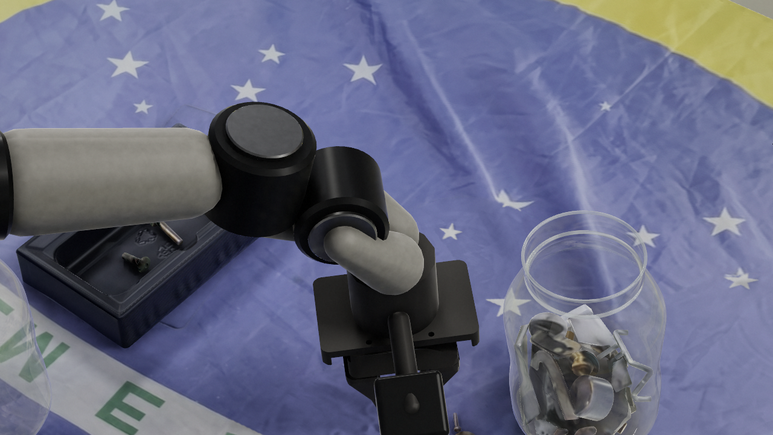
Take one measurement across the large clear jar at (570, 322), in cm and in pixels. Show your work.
Actual size ≈ 10.3 cm
Opposite edges: (503, 322), (666, 322)
Size in the image = 666 − 503 = 163 px
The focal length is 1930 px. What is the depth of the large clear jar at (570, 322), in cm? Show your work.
Depth = focal length × actual size / size in the image = 1930 × 10.3 / 163 = 122.0 cm
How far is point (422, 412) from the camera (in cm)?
117.2
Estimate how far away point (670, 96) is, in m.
1.541
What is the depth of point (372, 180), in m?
1.161
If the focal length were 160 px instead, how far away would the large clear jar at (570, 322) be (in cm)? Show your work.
Depth = focal length × actual size / size in the image = 160 × 10.3 / 163 = 10.1 cm
